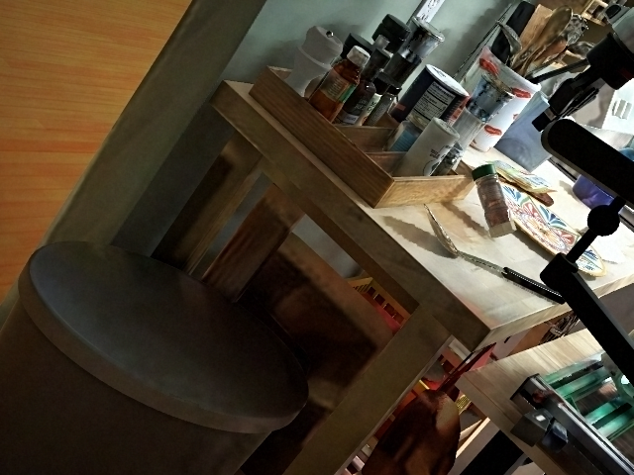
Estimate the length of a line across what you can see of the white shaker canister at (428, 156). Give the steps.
Physical span ≈ 4.9 cm
Opposite edges: (413, 145), (438, 164)
Span in pixels = √((438 - 413)² + (164 - 145)²) = 31 px
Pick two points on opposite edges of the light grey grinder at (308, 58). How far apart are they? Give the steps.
Physical span ≈ 5.7 cm
Opposite edges: (295, 49), (327, 71)
Span in pixels = √((327 - 295)² + (71 - 49)²) = 39 px
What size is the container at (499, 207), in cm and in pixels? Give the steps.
Physical span ≈ 10.1 cm
Opposite edges: (484, 176), (504, 235)
Span in pixels = √((504 - 484)² + (235 - 176)²) = 62 px
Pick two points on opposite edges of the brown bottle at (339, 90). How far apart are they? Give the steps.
Physical span ≈ 4.3 cm
Opposite edges: (324, 79), (348, 96)
Span in pixels = √((348 - 324)² + (96 - 79)²) = 29 px
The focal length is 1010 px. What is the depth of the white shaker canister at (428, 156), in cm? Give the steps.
Depth = focal length · physical span / span in pixels = 1010 · 4.9 / 31 = 159.6 cm
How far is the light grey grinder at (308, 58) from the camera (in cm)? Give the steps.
Depth = focal length · physical span / span in pixels = 1010 · 5.7 / 39 = 147.6 cm
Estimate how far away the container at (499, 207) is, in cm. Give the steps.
Depth = focal length · physical span / span in pixels = 1010 · 10.1 / 62 = 164.5 cm
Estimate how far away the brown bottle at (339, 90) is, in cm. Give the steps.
Depth = focal length · physical span / span in pixels = 1010 · 4.3 / 29 = 149.8 cm
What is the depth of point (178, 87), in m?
1.509
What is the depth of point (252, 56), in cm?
150.2
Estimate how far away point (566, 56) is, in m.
2.463
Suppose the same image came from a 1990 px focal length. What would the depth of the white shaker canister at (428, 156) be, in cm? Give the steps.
Depth = focal length · physical span / span in pixels = 1990 · 4.9 / 31 = 314.5 cm
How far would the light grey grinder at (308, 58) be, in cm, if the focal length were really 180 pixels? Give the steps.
Depth = focal length · physical span / span in pixels = 180 · 5.7 / 39 = 26.3 cm
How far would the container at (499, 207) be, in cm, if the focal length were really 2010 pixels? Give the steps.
Depth = focal length · physical span / span in pixels = 2010 · 10.1 / 62 = 327.4 cm
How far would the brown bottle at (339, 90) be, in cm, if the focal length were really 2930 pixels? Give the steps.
Depth = focal length · physical span / span in pixels = 2930 · 4.3 / 29 = 434.4 cm
